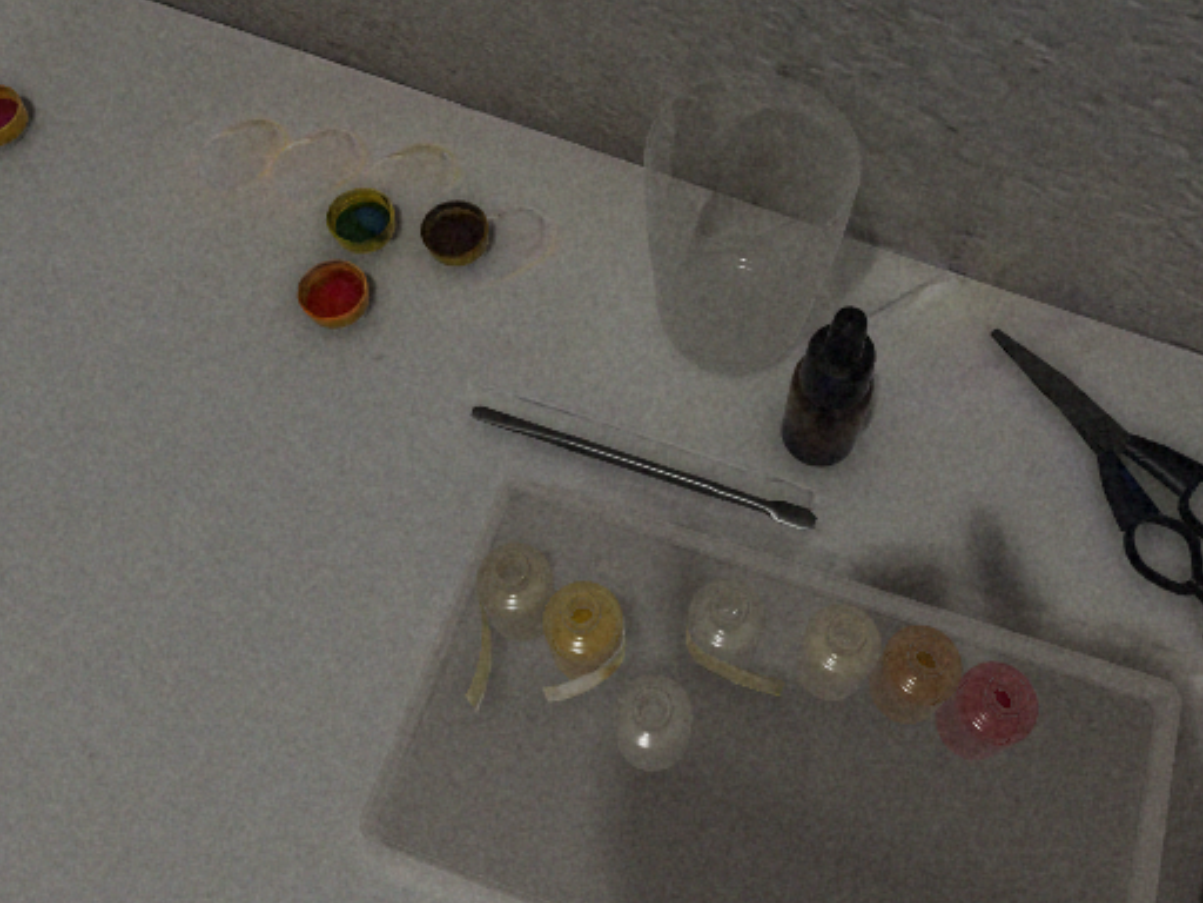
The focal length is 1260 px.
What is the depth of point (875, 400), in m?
0.483
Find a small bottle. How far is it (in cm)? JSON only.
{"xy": [905, 669], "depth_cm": 39.7}
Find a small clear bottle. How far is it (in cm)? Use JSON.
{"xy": [717, 638], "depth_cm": 40.4}
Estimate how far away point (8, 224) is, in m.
0.515
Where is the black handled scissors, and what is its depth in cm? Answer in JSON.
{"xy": [1110, 433], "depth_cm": 47.2}
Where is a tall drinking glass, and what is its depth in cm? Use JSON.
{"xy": [746, 217], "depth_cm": 48.6}
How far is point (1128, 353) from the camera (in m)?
0.494
